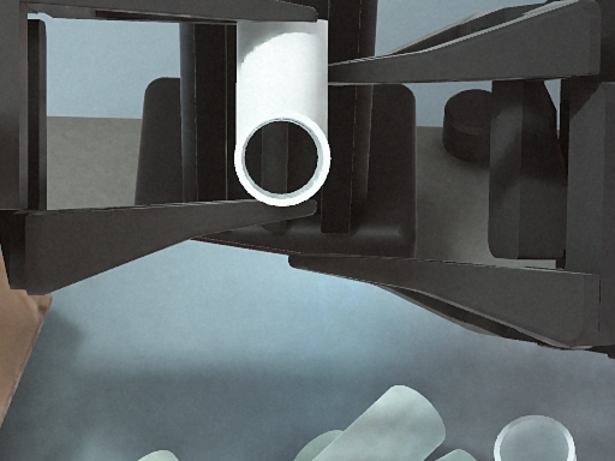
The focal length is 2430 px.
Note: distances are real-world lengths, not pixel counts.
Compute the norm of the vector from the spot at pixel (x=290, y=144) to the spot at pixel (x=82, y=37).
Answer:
1.9 feet.
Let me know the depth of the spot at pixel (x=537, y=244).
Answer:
2.3 feet.
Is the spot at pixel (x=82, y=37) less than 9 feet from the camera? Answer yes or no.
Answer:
Yes.
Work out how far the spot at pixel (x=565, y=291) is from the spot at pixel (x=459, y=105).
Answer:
2.8 feet.
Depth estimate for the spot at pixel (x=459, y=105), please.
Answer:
4.9 feet.
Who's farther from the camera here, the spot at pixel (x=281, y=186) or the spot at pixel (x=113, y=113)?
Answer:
The spot at pixel (x=113, y=113).
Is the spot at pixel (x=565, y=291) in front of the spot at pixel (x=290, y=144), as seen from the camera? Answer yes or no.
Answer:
Yes.
